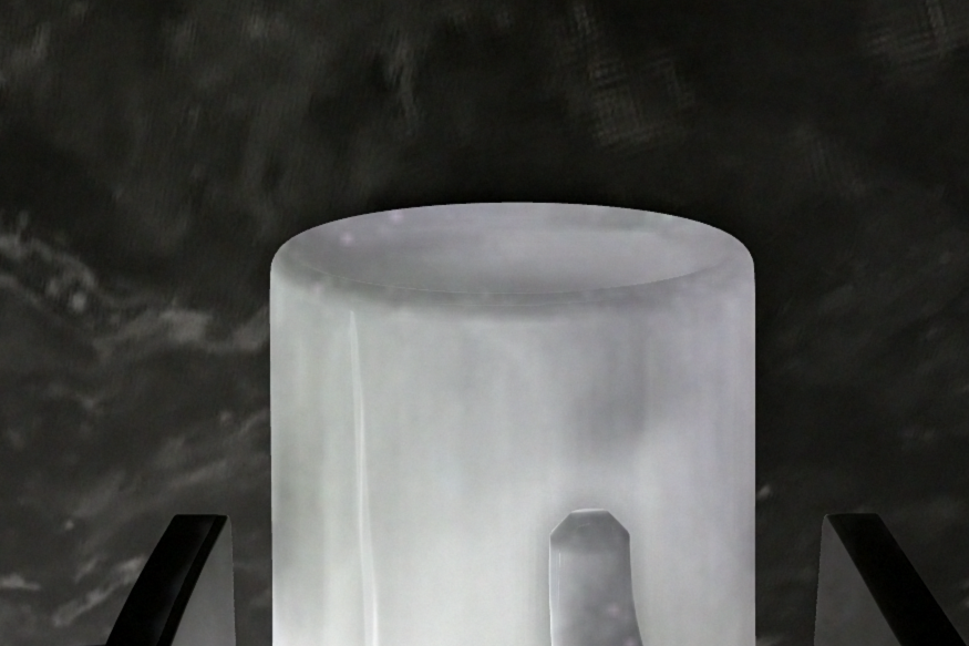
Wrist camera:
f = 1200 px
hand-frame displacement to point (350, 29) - Left by 26 millimeters, up by 68 millimeters and forward by 37 millimeters.
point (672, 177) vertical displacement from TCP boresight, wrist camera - Up by 45 millimeters.
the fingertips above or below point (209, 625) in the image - Above.
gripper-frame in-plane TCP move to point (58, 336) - Left by 76 millimeters and up by 18 millimeters.
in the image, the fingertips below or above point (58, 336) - Below.
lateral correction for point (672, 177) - Right.
